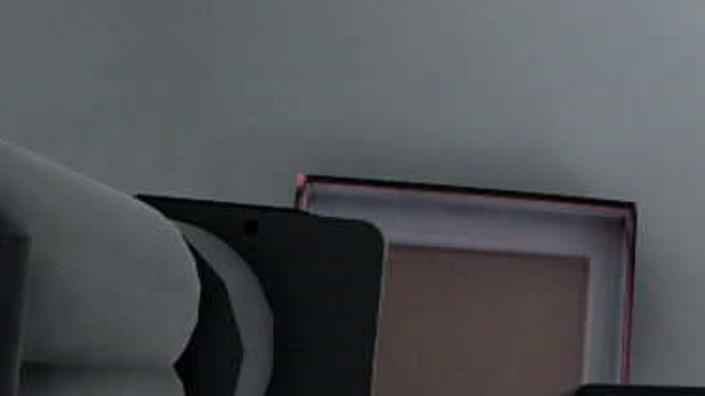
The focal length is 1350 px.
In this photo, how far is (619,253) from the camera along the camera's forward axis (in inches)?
18.62

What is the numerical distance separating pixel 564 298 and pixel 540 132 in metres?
0.070

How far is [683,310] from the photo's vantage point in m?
0.490

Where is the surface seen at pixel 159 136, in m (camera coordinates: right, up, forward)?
(-0.074, 0.024, 0.519)

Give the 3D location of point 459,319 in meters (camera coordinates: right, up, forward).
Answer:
(0.038, -0.043, 0.473)

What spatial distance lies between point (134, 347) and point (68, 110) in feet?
0.981

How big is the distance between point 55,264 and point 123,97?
11.95 inches

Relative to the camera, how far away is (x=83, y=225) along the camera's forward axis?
0.231 metres

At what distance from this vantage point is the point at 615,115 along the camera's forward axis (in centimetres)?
50.6

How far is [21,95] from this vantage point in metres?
0.527

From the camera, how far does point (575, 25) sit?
1.688 ft

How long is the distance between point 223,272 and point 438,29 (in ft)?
0.883

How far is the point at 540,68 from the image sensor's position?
0.512 meters

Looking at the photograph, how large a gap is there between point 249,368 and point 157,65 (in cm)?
27.4

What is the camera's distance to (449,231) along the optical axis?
0.480 metres

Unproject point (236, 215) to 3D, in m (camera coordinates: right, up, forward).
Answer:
(-0.026, -0.004, 0.307)

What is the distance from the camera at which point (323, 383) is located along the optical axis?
0.995 feet
